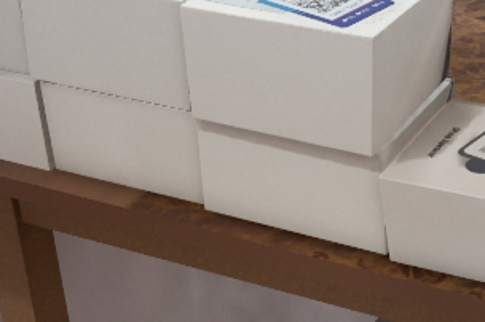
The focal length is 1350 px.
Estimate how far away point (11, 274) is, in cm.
126.3
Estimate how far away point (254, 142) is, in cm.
100.3
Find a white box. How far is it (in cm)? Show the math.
Location: (238, 62)
Edges: (185, 58), (449, 58)
Size in pixels = 449 - 185 = 264 px
Real size: about 19.9 cm
Depth = focal length * real size / size in pixels = 1350 * 19.9 / 264 = 101.8 cm
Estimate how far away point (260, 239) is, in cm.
101.8
